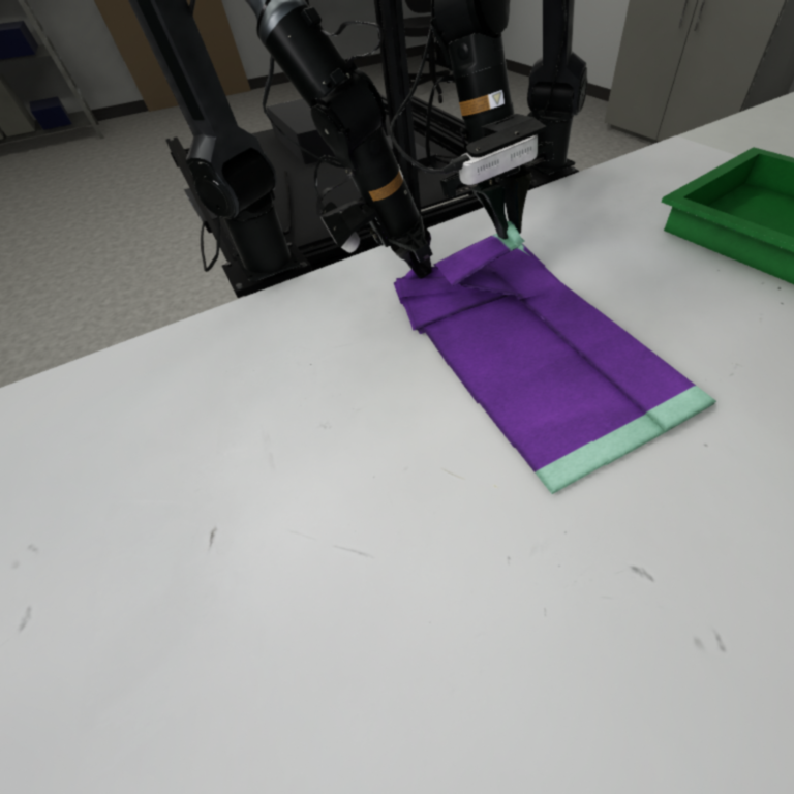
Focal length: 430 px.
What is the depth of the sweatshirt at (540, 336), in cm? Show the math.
Physical span ≈ 33.0 cm
Edge pixels: (465, 248), (635, 449)
Span in pixels = √((635 − 465)² + (449 − 248)²) = 263 px
Distance = focal length × physical span ÷ span in pixels = 430 × 33.0 ÷ 263 = 54.0 cm
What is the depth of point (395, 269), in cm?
68.1
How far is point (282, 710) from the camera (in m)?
0.314
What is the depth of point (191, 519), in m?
0.415
